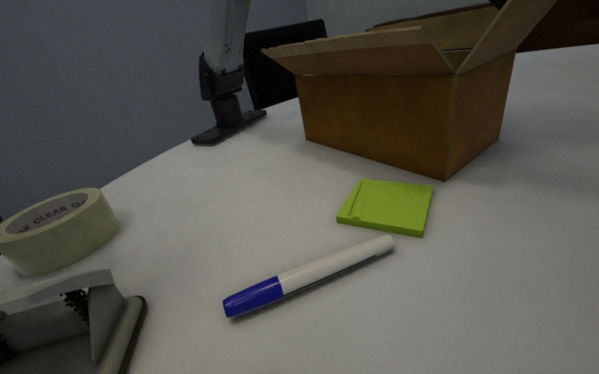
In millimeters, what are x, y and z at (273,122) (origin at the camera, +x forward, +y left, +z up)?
(625, 61, 152)

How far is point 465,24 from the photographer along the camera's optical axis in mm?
352

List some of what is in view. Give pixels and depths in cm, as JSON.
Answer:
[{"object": "brown cardboard box", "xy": [413, 110], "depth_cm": 28.2}, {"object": "white marker", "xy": [323, 270], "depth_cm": 19.5}, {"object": "tape roll", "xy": [33, 231], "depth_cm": 26.1}]

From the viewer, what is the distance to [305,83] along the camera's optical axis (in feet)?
1.35

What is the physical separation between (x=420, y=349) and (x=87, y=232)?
0.33 m

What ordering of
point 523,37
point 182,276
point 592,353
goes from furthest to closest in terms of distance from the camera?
point 523,37 > point 182,276 > point 592,353

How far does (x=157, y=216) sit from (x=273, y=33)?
1.15 metres

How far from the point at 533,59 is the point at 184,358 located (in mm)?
968

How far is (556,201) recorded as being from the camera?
23.3 centimetres

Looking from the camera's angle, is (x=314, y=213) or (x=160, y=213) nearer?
(x=314, y=213)

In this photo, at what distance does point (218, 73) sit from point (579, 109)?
585 mm

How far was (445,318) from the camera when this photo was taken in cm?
16.3

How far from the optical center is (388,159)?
340 millimetres

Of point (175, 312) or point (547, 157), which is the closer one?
point (175, 312)

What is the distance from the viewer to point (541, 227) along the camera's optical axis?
0.21 m

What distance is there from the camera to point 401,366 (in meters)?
0.14

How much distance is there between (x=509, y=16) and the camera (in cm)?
20.7

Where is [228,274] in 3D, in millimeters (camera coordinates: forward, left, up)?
(227, 61, -75)
